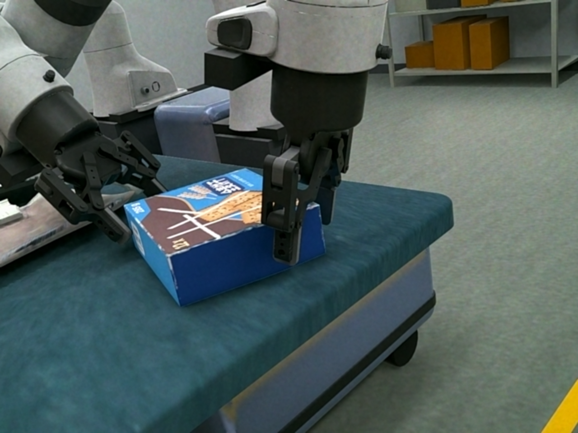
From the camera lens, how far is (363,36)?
432 millimetres

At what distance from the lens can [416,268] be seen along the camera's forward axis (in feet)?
4.761

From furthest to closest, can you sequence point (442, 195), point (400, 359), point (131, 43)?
1. point (400, 359)
2. point (131, 43)
3. point (442, 195)

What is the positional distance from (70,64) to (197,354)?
1.497 feet

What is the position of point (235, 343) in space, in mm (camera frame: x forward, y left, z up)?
(460, 40, -95)

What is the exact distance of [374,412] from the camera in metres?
1.417

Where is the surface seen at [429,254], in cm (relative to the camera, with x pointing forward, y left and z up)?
(149.2, -34.0, -9.2)

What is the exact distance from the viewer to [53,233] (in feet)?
2.226

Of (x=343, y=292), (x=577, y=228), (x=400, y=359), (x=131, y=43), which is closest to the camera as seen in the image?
(x=343, y=292)

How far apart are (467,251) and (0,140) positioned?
167.5cm

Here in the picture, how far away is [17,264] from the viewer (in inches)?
26.64

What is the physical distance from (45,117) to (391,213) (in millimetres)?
369

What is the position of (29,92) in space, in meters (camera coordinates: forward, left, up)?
(0.630, 0.265, 0.127)

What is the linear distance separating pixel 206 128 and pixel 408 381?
78.9 centimetres

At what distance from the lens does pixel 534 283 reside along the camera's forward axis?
1.808 metres

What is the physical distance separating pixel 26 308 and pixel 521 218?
77.75 inches

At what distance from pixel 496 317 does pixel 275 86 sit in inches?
54.88

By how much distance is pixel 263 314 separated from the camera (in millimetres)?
492

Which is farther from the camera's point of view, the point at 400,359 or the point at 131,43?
the point at 400,359

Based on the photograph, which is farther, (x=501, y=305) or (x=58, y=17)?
(x=501, y=305)

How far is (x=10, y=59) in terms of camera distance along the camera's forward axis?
0.635m

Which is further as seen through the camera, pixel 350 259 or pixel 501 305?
pixel 501 305

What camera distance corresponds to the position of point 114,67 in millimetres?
1341
